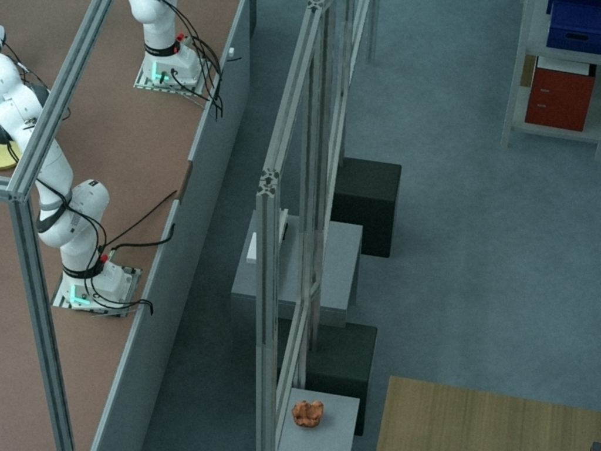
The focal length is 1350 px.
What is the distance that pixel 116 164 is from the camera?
461.8cm

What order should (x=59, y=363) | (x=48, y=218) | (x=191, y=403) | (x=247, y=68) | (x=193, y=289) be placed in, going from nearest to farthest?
1. (x=59, y=363)
2. (x=48, y=218)
3. (x=191, y=403)
4. (x=193, y=289)
5. (x=247, y=68)

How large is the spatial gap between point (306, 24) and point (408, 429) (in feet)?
4.139

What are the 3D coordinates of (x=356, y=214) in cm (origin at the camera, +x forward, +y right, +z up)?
(517.6, 21.4, 4.4)

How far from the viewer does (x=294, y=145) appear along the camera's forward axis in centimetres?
575.5

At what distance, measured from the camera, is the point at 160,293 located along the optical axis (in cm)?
453.2

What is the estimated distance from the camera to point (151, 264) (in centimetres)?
432.1

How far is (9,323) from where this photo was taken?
414.3cm

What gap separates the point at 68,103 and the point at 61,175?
0.720 metres

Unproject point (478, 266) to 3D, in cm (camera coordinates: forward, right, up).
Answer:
(532.0, 69.7, -16.0)

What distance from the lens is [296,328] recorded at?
4.209 m

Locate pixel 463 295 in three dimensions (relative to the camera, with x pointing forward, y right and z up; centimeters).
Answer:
(521.7, 62.9, -27.0)

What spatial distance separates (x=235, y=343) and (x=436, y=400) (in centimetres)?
106.7

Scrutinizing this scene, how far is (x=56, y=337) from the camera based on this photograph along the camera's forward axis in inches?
161.86

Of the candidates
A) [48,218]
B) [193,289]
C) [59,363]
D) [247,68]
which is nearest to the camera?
[59,363]

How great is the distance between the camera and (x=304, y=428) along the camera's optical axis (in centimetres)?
447.1

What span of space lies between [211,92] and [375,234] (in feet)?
2.878

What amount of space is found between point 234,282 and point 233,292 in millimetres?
42

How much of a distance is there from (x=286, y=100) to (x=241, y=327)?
174.1 cm

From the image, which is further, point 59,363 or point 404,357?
point 404,357

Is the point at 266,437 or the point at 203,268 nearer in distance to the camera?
the point at 266,437

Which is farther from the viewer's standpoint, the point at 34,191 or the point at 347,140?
the point at 347,140

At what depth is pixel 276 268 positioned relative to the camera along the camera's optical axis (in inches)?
126.31
